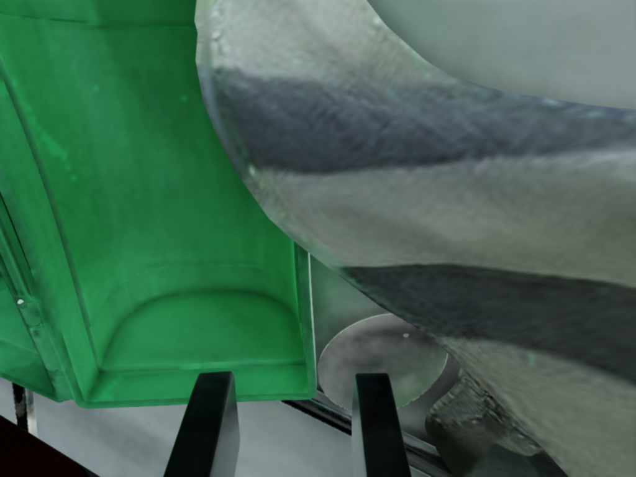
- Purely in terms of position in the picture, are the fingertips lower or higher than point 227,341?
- lower
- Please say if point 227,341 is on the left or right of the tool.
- left
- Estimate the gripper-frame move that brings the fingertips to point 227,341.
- 0.027 metres left; 0.024 metres down; 0.055 metres forward
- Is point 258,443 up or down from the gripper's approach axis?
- down
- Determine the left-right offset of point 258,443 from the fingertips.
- 0.025 metres left
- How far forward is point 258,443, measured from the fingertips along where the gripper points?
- 0.093 metres
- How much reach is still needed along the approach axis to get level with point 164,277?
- 0.069 metres
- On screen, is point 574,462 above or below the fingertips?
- below
